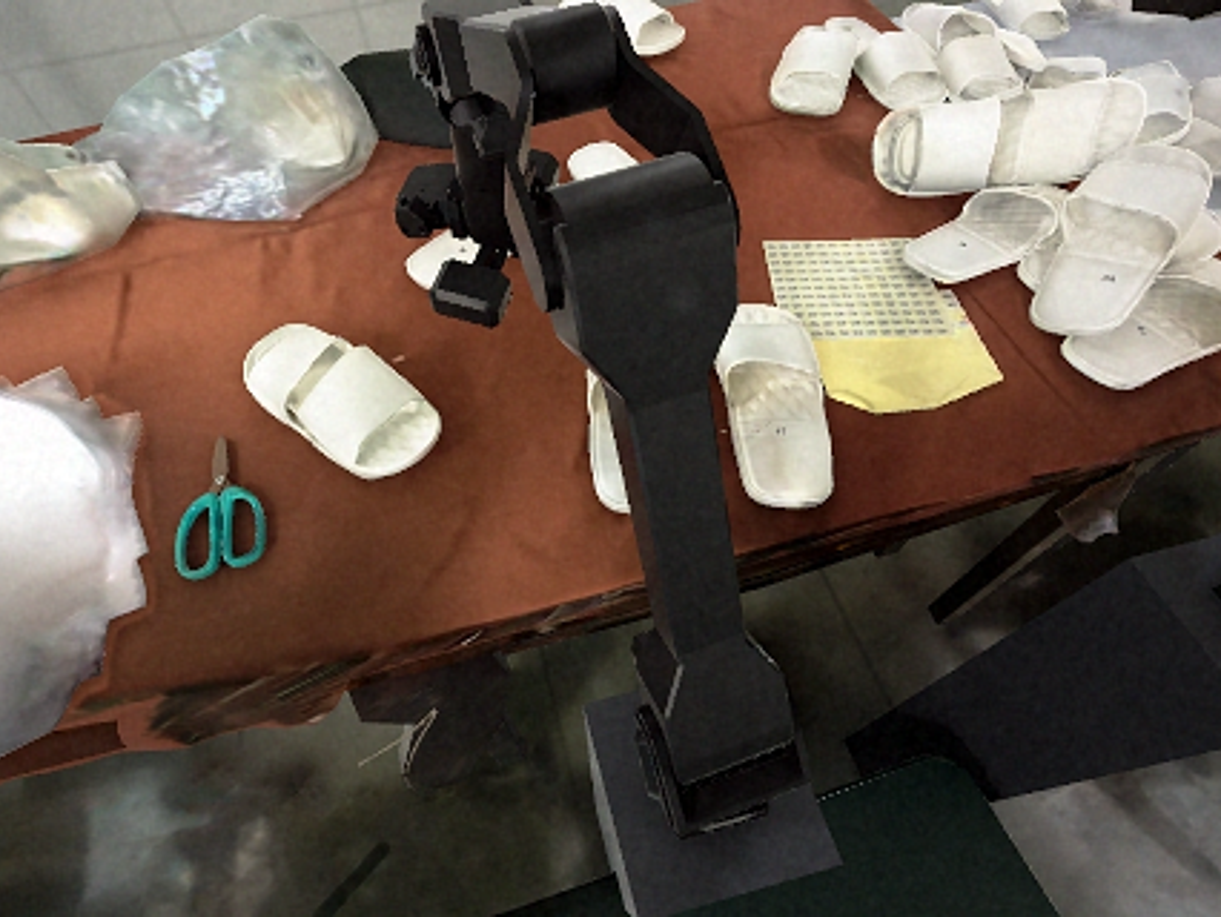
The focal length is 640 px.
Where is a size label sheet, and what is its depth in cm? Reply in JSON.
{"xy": [855, 273], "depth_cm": 72.6}
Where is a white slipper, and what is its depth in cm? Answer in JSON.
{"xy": [1102, 262], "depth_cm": 65.5}
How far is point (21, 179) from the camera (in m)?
0.801
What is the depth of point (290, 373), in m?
0.638
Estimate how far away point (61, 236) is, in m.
0.789
